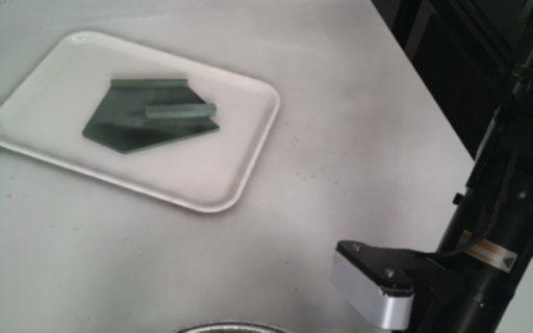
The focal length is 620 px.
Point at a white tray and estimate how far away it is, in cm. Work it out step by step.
Position in the image: (248, 114)
Edge pixels: (25, 79), (258, 155)
Span in the image = √((258 - 25)² + (155 - 79)²) = 245 px
Real span ≈ 26.1 cm
Depth = focal length × real span / span in the image = 620 × 26.1 / 245 = 66.0 cm
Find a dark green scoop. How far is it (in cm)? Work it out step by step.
Position in the image: (120, 127)
Edge pixels: (91, 116), (207, 116)
Span in the image = 207 - 91 = 116 px
Real span ≈ 11.8 cm
Depth = focal length × real span / span in the image = 620 × 11.8 / 116 = 63.1 cm
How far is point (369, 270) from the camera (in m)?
0.37
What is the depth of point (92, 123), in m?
0.63
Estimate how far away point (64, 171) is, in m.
0.59
